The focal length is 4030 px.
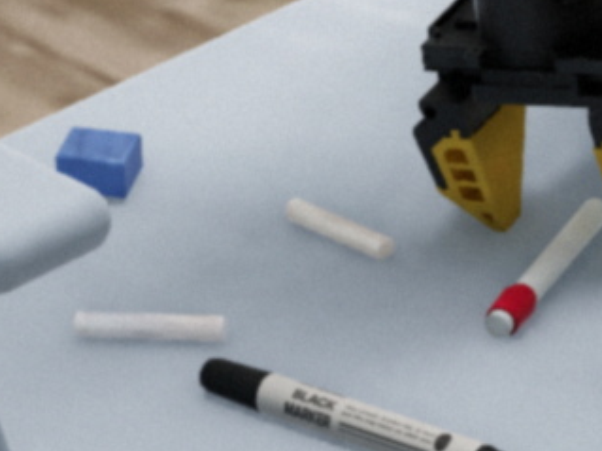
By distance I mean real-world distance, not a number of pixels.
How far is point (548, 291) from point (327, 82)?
0.218m

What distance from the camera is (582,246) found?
66.81 inches

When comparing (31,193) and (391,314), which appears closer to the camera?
(31,193)

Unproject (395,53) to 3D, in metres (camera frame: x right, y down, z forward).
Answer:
(0.044, -0.080, 1.870)

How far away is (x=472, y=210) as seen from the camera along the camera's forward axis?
1.715 metres

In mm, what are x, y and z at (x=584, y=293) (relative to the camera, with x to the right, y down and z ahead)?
(117, 28, 1671)

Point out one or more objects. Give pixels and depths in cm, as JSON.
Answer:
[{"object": "white marker", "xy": [319, 402], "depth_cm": 158.0}, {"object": "white cylindrical stick", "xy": [146, 327], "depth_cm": 165.0}]

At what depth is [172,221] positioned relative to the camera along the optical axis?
174.0 cm

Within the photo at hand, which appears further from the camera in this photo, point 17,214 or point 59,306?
point 59,306

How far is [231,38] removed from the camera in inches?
74.50

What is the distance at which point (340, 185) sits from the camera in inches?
69.34

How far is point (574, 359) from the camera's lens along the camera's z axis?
63.99 inches

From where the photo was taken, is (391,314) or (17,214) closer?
(17,214)

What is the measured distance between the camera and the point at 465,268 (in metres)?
1.693

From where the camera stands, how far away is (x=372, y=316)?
1.663 metres

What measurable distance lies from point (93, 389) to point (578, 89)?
0.231 metres

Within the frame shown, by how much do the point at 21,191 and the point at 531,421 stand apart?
0.922 ft

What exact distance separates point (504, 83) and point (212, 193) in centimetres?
16.8
